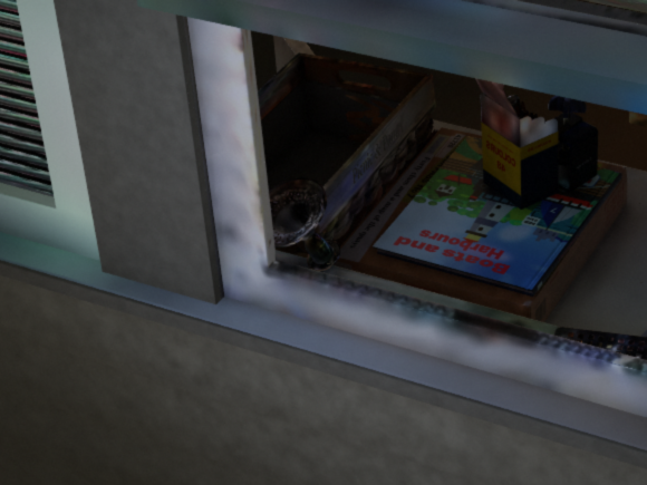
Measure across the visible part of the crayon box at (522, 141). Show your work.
Actual size ≈ 9.2 cm
Opposite edges: (482, 145), (557, 139)
Size in pixels = √((557 - 482)² + (145 - 139)²) = 75 px
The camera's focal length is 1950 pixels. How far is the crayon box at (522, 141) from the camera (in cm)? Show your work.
Depth = focal length · actual size / size in pixels = 1950 · 9.2 / 75 = 239.2 cm
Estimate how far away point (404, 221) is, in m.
2.285
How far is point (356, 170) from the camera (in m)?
2.292
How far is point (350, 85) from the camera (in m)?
2.489
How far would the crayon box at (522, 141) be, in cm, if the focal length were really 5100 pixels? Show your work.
Depth = focal length · actual size / size in pixels = 5100 · 9.2 / 75 = 625.6 cm
